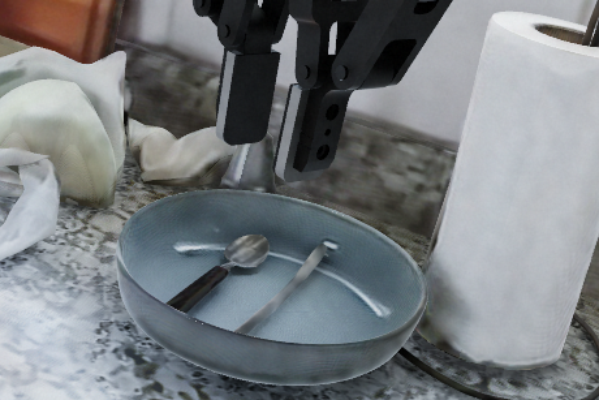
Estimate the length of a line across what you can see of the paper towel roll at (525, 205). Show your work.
Real size ~ 20.5 cm
Edges: (482, 366), (576, 23)
Apparent size = sqrt((576 - 482)**2 + (366 - 23)**2) = 356 px
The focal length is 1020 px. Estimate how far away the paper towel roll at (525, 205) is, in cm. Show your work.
Depth = focal length * real size / apparent size = 1020 * 20.5 / 356 = 58.7 cm
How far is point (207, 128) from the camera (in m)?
0.814
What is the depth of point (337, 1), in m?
0.356
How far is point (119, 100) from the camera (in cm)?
79.2
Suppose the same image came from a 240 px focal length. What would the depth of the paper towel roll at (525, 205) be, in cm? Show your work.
Depth = focal length * real size / apparent size = 240 * 20.5 / 356 = 13.8 cm
